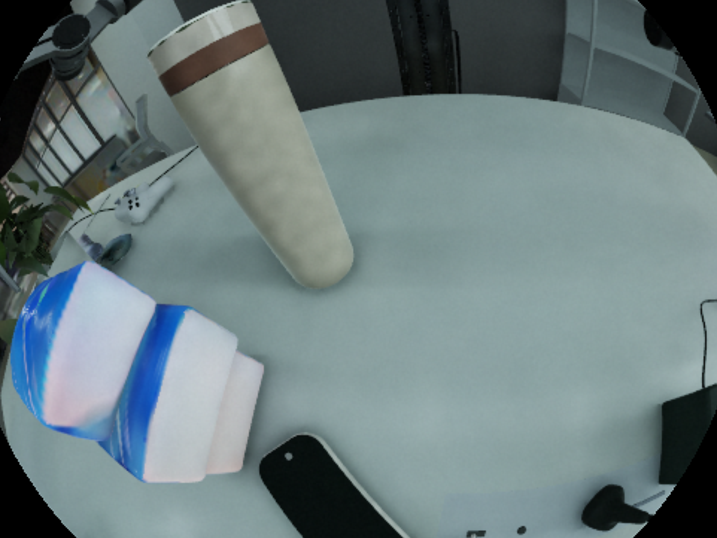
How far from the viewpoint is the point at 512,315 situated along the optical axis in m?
0.188

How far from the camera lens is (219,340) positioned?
144 millimetres

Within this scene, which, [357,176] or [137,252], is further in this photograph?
[137,252]

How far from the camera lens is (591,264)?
188mm

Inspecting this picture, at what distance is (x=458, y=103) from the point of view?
0.388 m

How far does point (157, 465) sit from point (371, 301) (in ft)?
0.641

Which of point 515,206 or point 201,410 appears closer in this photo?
point 201,410

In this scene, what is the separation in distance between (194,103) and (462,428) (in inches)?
9.73

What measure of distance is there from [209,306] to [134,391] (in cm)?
16.9

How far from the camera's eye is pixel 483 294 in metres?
0.204

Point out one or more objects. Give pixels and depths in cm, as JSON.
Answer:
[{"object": "black rounded slab", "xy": [307, 470], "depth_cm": 14.6}, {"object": "tissue pack", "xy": [69, 312], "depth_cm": 7.4}, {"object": "cream cylinder", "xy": [176, 54], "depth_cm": 7.0}, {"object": "teal oval shell", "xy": [114, 252], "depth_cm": 35.7}, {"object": "white game controller", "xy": [139, 200], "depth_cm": 39.6}, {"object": "cream water cup", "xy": [246, 154], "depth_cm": 12.1}]

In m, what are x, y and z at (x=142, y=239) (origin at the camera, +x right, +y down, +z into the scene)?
(-0.406, -0.055, 0.388)

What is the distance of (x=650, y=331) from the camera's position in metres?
0.135

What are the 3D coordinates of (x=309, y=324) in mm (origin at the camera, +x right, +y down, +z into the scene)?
(-42, 47, 224)

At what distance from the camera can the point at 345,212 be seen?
28.9 cm

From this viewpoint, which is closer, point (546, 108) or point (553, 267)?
point (553, 267)

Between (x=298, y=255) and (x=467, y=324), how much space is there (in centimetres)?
13.9

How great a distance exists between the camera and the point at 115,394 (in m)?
0.092
